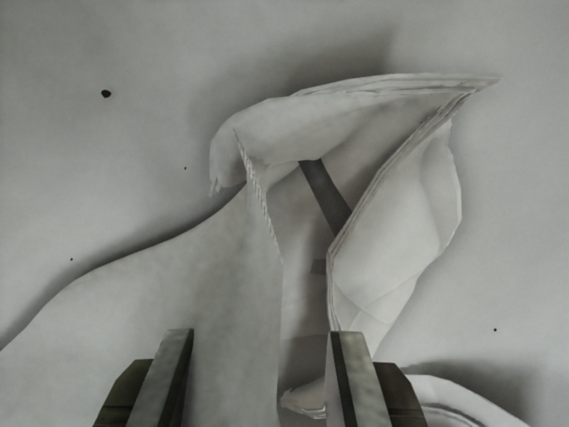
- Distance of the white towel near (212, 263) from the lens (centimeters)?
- 9.3 cm
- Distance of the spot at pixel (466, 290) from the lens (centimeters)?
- 14.0 cm
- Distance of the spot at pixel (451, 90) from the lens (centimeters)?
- 8.0 cm
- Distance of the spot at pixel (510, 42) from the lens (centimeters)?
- 11.2 cm
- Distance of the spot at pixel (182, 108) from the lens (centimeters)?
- 11.8 cm
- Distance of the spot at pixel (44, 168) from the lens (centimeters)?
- 12.3 cm
